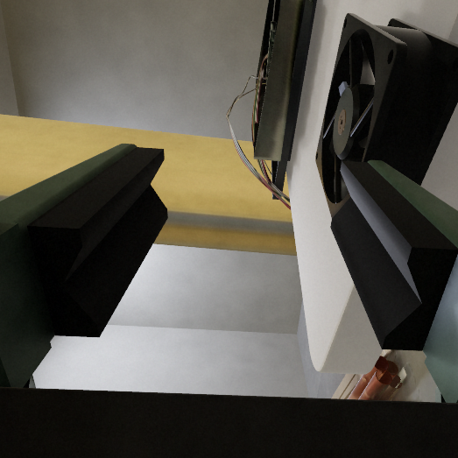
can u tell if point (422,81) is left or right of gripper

right

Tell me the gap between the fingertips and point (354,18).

9.9 centimetres

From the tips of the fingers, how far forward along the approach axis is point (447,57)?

2.7 centimetres

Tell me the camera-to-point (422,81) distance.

11.7 centimetres

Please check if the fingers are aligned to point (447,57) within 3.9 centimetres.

no

